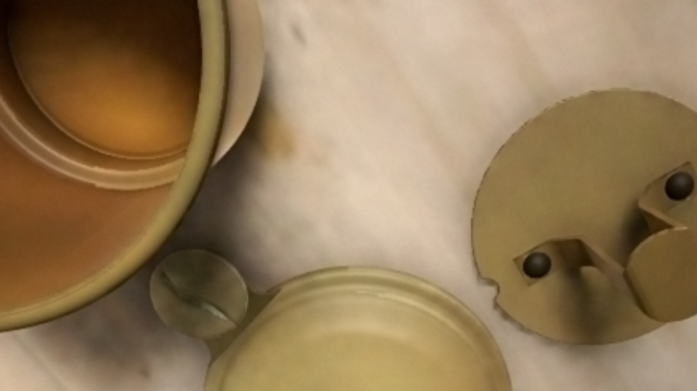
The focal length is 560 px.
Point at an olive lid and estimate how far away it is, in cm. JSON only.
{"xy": [630, 220], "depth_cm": 12.2}
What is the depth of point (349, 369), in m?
0.123
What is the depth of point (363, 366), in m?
0.123
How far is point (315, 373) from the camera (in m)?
0.123
